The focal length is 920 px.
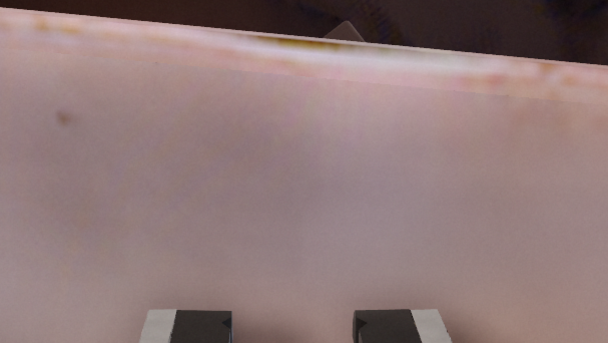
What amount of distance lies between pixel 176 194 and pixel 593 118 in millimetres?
81

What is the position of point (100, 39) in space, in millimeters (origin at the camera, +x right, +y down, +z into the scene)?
(-38, -24, 170)

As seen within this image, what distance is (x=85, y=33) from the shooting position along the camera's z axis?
169 mm

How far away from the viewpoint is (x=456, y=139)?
177 millimetres

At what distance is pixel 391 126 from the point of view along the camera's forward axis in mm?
176

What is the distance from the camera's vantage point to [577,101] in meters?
0.177

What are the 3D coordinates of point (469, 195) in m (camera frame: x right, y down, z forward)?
(0.032, 0.005, 0.180)

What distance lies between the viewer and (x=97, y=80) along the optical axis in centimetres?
17.1

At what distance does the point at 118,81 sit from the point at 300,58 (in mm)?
34

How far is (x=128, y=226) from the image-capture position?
17.9 centimetres

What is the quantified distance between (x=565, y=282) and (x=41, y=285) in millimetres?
105

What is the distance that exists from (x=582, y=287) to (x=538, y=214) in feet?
0.062

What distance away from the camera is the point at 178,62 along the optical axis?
17.1cm

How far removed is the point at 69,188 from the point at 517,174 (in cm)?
8.7

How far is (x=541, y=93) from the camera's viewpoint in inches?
6.95

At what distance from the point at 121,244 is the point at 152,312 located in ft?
0.092

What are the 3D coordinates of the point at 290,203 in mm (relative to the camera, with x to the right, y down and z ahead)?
(-3, 6, 179)

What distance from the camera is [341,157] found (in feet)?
0.581
